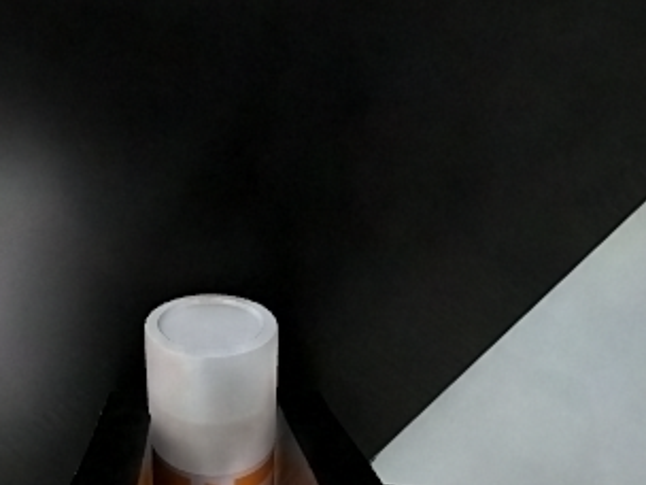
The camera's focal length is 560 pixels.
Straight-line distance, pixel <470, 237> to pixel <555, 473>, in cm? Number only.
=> 89.2
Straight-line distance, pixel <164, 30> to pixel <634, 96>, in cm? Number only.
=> 7.0
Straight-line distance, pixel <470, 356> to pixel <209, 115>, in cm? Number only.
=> 5.8
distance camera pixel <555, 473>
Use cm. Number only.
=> 89.1
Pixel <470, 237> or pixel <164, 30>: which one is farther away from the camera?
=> pixel <470, 237>
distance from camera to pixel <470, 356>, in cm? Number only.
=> 10.2
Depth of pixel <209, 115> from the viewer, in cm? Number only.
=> 7.9
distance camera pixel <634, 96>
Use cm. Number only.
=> 9.4
